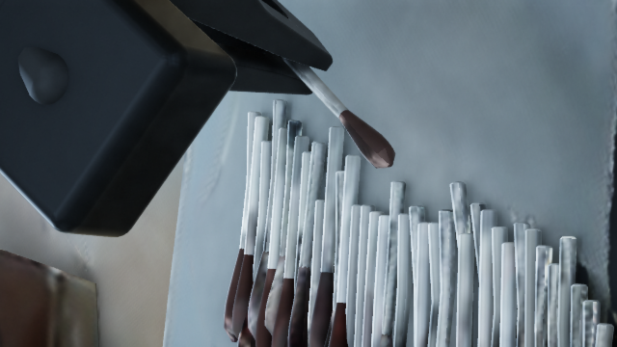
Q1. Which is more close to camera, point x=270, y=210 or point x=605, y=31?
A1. Point x=605, y=31.

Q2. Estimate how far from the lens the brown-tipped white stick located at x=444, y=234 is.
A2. It's about 0.51 meters away.

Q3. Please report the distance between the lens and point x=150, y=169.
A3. I'd estimate 0.41 meters.

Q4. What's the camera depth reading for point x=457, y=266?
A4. The camera is 0.51 meters from point x=457, y=266.

